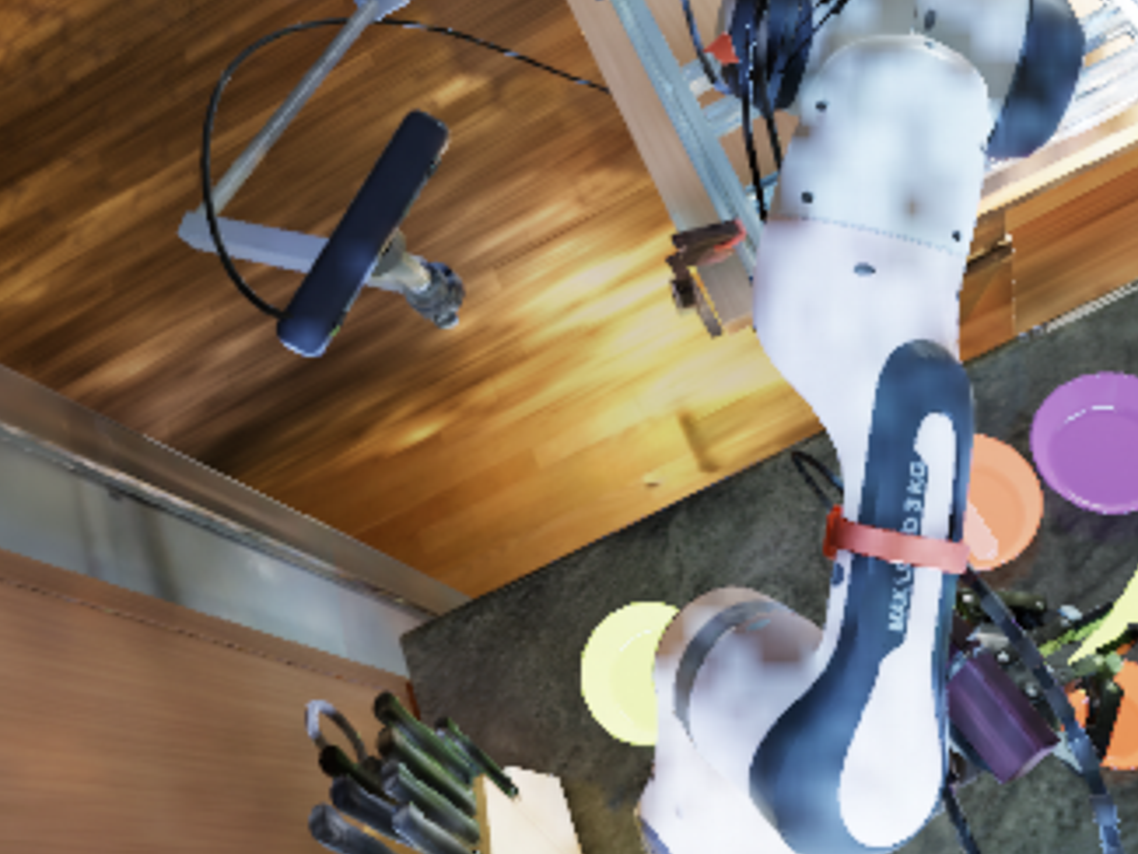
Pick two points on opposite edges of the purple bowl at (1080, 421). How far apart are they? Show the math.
Actual size ≈ 11.6 cm
Edges: (1111, 374), (1111, 513)
Apparent size = 513 − 374 = 139 px
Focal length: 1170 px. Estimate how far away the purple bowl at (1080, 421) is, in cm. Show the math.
Depth = focal length × actual size ÷ apparent size = 1170 × 11.6 ÷ 139 = 97.6 cm
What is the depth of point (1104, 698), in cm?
73.3
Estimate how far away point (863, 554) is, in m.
0.556
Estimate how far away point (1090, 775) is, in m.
0.523
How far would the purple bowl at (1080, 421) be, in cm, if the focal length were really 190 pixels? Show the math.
Depth = focal length × actual size ÷ apparent size = 190 × 11.6 ÷ 139 = 15.9 cm
